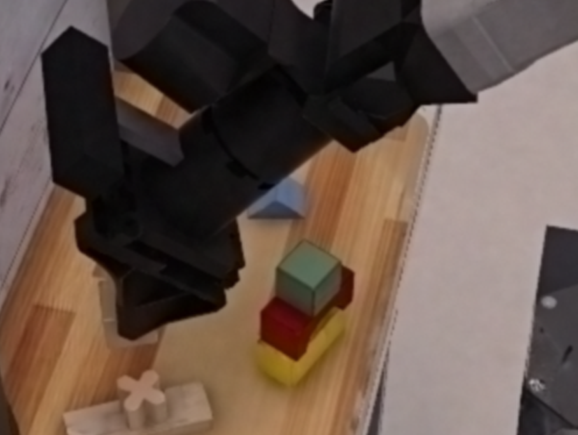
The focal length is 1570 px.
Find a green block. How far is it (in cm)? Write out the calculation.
Pixel: (307, 267)
Edges: (291, 304), (323, 251)
Span in pixels = √((323 - 291)² + (304 - 251)²) = 62 px
True span ≈ 3.9 cm
Distance from the camera = focal length · true span / span in pixels = 1570 · 3.9 / 62 = 98.8 cm
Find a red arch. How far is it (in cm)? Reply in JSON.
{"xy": [291, 341], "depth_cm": 95.8}
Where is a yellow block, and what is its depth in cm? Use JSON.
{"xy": [289, 369], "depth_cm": 97.9}
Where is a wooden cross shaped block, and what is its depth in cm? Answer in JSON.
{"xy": [153, 404], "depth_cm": 94.5}
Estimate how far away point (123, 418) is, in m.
0.97
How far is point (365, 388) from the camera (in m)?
1.00
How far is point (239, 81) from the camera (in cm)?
76.4
